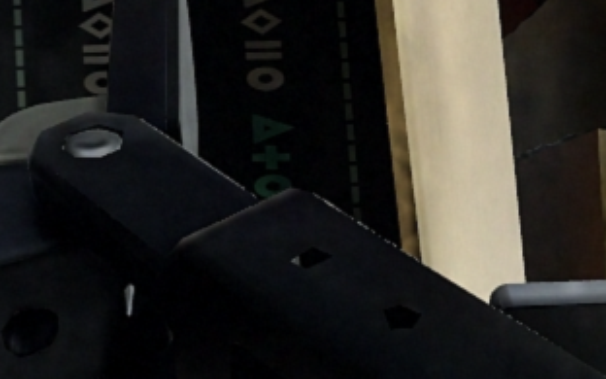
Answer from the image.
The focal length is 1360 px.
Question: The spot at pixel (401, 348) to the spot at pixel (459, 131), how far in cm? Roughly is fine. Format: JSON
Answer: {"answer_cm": 12}

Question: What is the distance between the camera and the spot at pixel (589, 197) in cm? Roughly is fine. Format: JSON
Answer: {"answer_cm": 28}

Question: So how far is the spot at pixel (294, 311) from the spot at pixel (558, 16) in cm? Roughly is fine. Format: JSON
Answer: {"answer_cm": 56}

